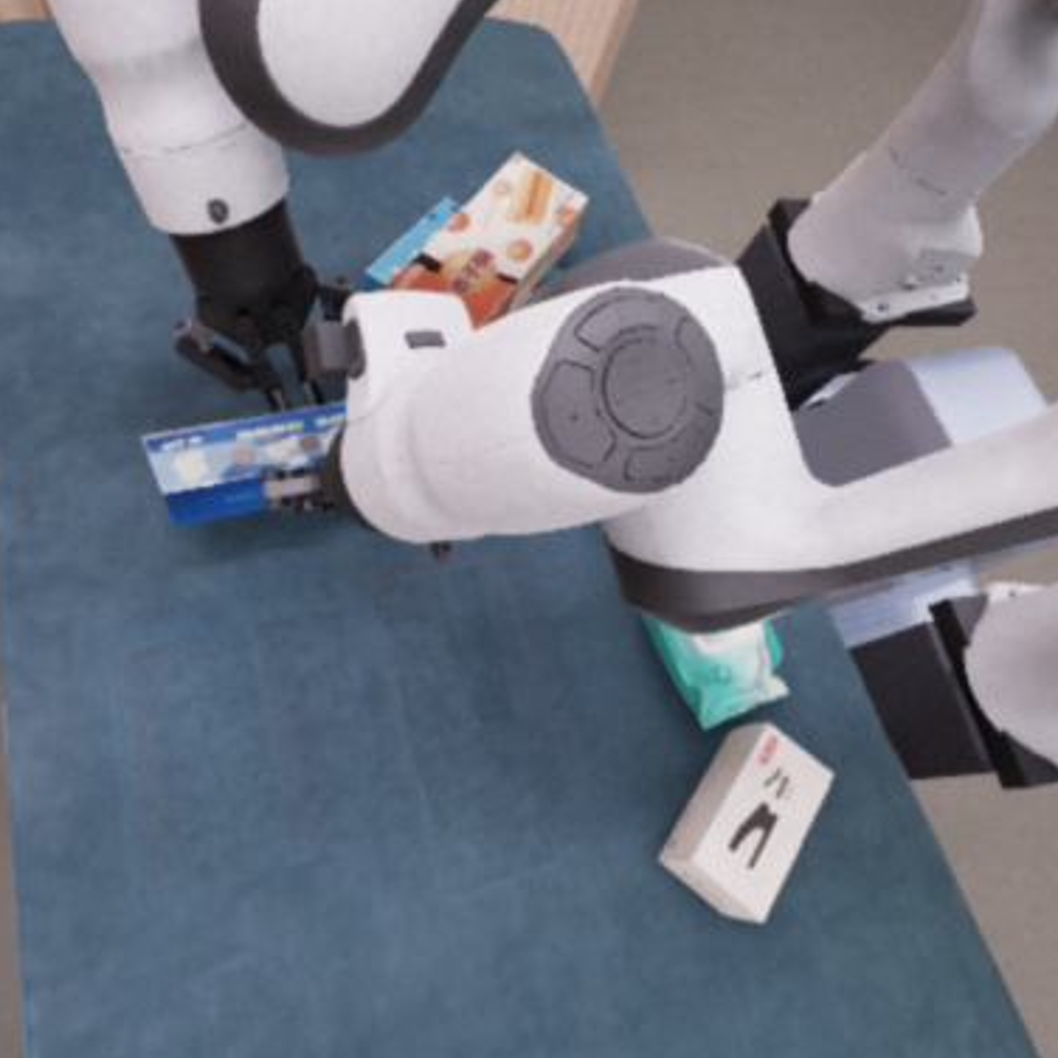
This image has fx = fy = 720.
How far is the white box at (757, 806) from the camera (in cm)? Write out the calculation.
Physical span ≈ 13.5 cm
Edge pixels: (706, 898), (793, 742)
Apparent span = √((793 - 706)² + (898 - 742)²) = 179 px
Depth = focal length · physical span / apparent span = 720 · 13.5 / 179 = 54.3 cm
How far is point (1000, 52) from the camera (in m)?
0.612
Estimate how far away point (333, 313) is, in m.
0.502
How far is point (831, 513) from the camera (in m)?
0.294
